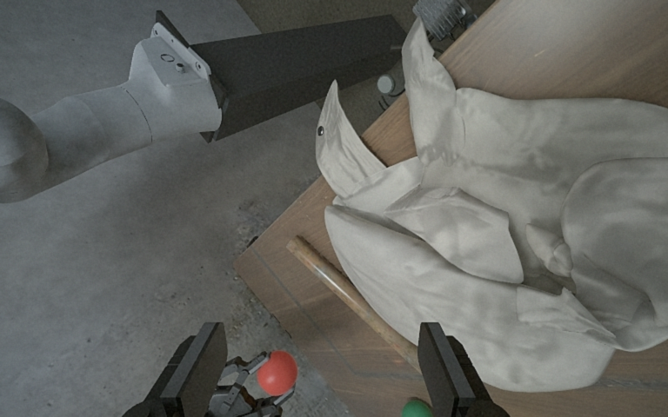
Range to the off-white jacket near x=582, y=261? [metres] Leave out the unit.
0.251

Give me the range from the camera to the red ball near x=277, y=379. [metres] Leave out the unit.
0.440

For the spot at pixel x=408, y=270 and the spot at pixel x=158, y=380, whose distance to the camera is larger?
spot at pixel x=408, y=270

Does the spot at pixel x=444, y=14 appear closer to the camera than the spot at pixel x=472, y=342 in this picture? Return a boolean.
false

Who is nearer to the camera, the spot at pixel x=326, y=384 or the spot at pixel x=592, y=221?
spot at pixel x=592, y=221

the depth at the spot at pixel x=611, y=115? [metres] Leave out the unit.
0.256

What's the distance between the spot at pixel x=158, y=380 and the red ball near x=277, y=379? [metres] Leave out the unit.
0.388

